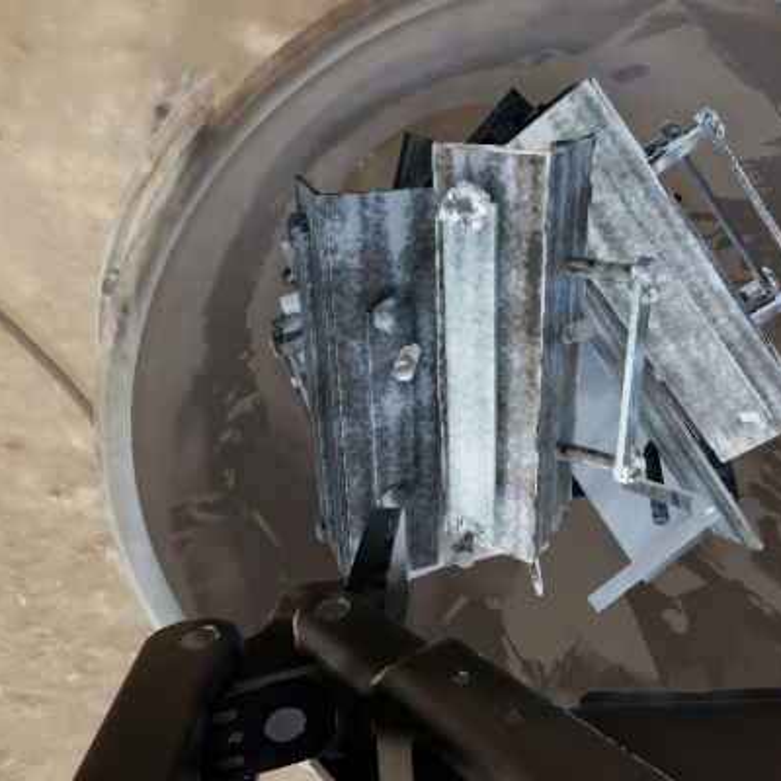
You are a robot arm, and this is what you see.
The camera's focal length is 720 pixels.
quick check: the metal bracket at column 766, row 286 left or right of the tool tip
The metal bracket at column 766, row 286? right.
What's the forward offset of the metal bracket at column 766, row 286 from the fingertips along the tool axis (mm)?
I'd say 191 mm.
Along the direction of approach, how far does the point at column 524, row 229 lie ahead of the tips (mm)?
110 mm.
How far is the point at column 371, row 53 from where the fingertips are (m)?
0.143 m, roughly.
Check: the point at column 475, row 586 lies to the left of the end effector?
yes
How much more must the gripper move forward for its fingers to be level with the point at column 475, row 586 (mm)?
About 205 mm, forward only.
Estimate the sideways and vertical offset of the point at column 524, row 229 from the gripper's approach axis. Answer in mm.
You'd move 9 mm to the left and 61 mm up.
